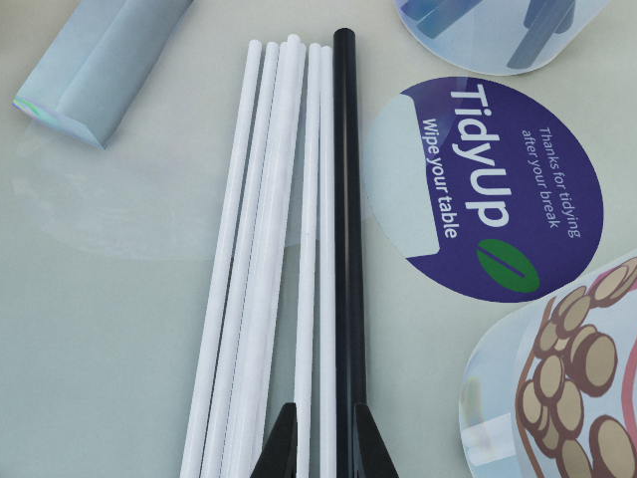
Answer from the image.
Distance (the black straw at 343,153, the white straw at 263,298) (millimetres)	71
Euclidean the spot at 585,452–the spot at 548,451 (millimetres)	14
foreground pick, the black straw at 343,153 vs the white straw at 263,298	white straw
